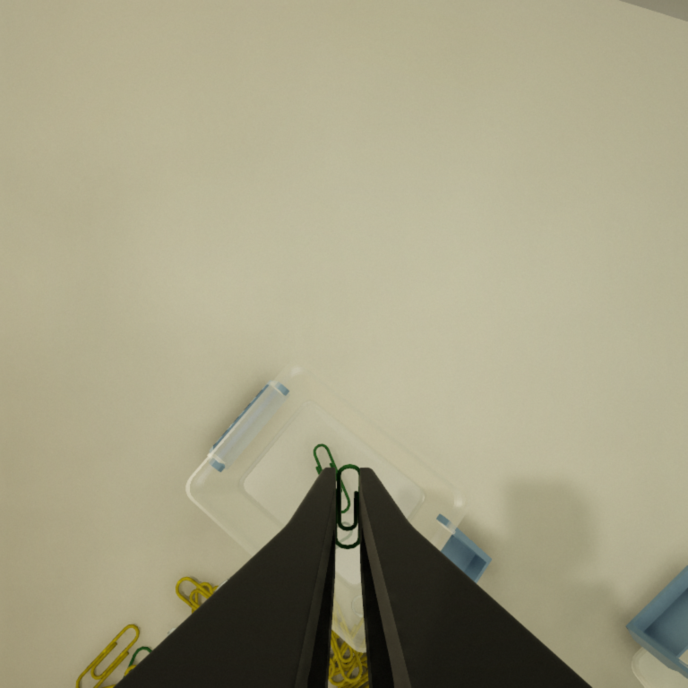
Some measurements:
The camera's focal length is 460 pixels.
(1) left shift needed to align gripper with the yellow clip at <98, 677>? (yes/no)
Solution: yes
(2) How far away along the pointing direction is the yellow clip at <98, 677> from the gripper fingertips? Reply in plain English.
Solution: Along the gripper's pointing direction, the yellow clip at <98, 677> lies ahead of the fingertips by 1.0 cm.
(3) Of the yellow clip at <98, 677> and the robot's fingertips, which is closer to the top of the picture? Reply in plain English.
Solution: The robot's fingertips are nearer the top of the picture than the yellow clip at <98, 677>.
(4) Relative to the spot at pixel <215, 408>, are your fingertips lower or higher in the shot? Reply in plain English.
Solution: In the shot, the fingertips appear lower than the spot at pixel <215, 408>.
